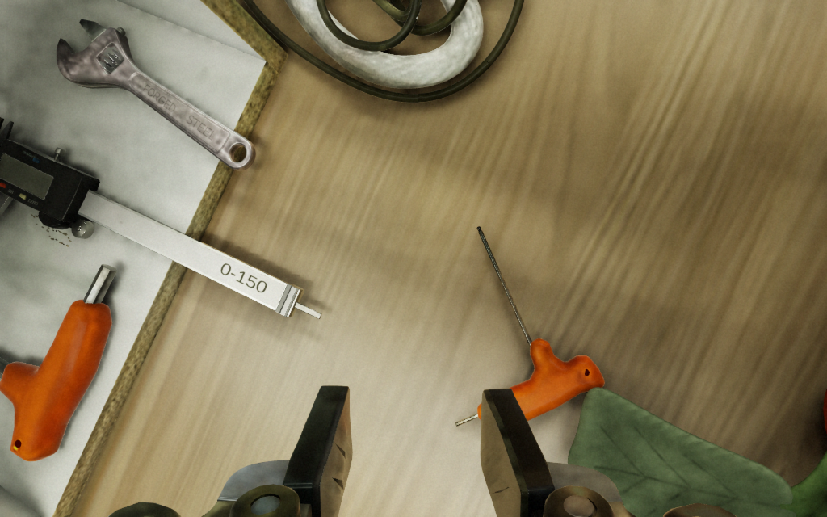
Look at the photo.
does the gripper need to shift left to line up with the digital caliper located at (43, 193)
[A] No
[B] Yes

B

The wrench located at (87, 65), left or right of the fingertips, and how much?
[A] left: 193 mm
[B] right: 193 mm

A

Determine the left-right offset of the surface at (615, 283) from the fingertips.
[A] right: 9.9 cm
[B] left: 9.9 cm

A

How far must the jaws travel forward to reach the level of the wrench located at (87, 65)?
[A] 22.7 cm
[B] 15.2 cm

A

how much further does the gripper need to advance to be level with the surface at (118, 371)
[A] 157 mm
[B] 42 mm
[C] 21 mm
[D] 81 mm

A

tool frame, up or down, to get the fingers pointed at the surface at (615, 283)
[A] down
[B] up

A

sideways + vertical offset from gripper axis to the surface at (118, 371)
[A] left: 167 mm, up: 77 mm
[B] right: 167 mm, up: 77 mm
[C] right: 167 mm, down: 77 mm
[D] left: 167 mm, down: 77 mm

D

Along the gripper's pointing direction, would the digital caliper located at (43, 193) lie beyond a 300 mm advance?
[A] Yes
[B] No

B

